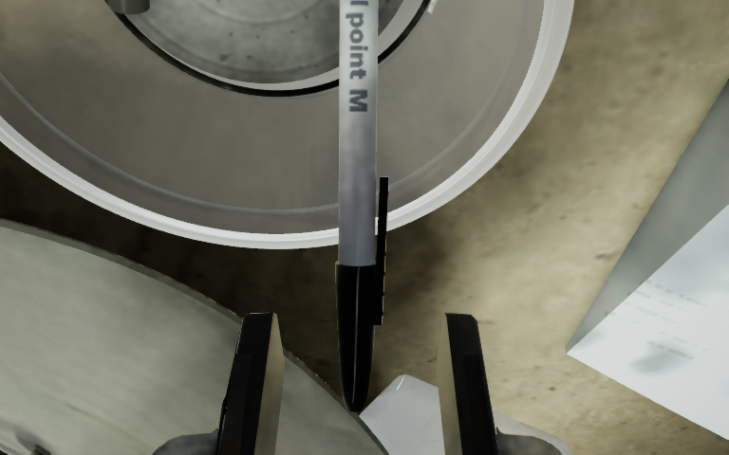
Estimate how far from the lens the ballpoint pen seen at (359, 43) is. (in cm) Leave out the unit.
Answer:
12.9
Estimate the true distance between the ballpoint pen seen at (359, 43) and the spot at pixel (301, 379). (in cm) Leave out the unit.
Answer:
8.6
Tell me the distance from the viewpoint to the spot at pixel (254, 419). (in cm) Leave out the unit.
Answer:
10.8
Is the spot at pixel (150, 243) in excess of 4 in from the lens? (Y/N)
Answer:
Y.
